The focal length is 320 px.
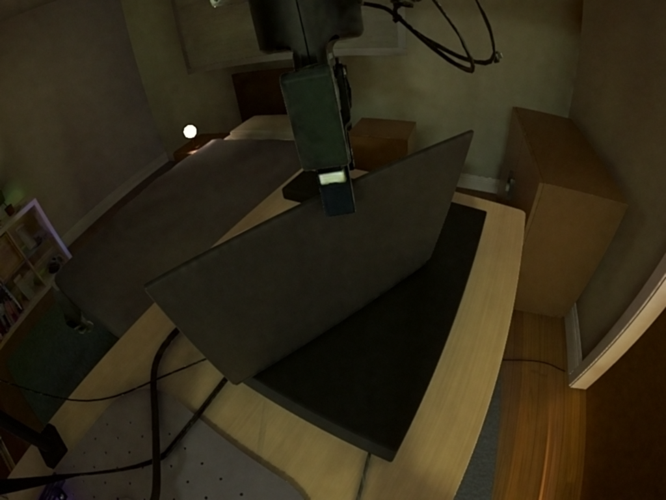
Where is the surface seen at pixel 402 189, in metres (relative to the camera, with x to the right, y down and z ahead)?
(0.066, -0.058, 0.293)

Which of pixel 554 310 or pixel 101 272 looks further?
pixel 554 310

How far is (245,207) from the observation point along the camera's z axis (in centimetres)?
161.5

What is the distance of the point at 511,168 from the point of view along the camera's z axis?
174.5 centimetres

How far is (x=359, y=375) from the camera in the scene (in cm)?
37.5

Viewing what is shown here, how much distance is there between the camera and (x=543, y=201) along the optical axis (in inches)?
44.17

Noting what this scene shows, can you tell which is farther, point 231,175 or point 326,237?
point 231,175

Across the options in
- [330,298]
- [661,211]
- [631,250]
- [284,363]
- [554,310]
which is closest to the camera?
[330,298]

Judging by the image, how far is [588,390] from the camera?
3.764 ft

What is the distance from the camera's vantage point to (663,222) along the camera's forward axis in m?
0.690

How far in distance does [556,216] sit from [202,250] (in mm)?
1600

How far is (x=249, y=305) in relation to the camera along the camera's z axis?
26.6 cm

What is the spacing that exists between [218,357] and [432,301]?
0.303 meters

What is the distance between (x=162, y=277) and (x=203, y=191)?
1.803m

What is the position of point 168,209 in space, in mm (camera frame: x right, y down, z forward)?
(-986, -239, 1727)

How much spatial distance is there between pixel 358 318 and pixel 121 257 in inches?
59.67

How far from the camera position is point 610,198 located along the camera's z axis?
966 millimetres
